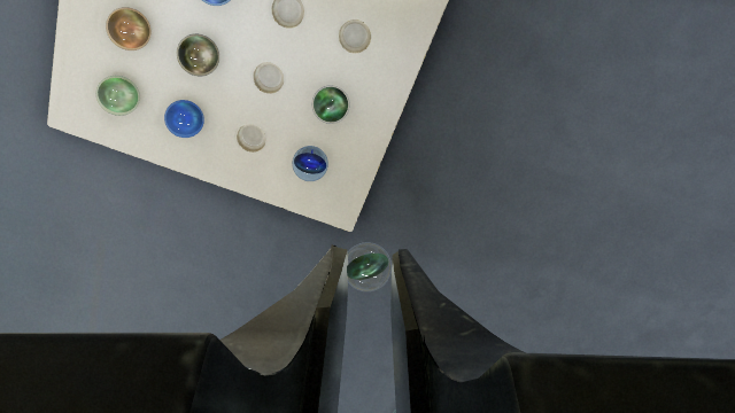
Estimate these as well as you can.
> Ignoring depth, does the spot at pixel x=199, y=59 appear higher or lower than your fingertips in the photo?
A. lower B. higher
B. higher
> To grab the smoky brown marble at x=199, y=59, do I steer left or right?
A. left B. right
A. left
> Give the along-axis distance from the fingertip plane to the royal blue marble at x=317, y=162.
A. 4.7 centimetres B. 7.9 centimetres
A. 4.7 centimetres
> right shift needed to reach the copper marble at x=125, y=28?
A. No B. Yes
A. No
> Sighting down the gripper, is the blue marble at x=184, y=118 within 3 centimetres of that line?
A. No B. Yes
A. No
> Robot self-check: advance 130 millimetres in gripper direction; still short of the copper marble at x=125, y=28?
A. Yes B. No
B. No
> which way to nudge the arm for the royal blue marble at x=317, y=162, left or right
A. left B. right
A. left
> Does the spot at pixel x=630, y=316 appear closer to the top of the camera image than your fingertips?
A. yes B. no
B. no
